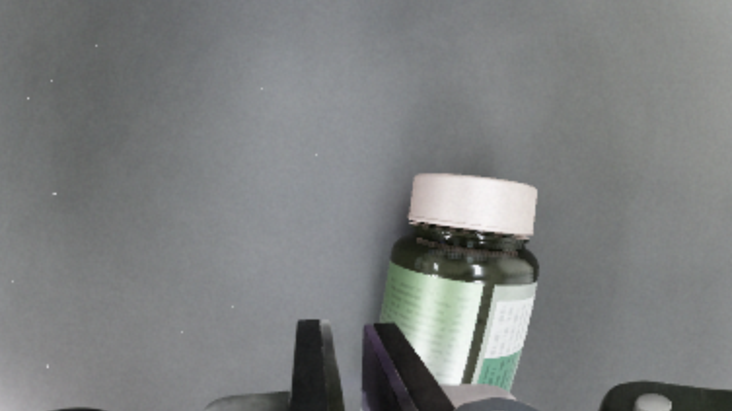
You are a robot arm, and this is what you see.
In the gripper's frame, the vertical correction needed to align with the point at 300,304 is 16 millimeters down.
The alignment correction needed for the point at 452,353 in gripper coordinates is 41 millimeters right and 18 millimeters down.
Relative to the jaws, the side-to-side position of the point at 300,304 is 13 millimeters left.
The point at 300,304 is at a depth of 176 millimeters.
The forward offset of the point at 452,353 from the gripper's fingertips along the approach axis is 41 millimeters.
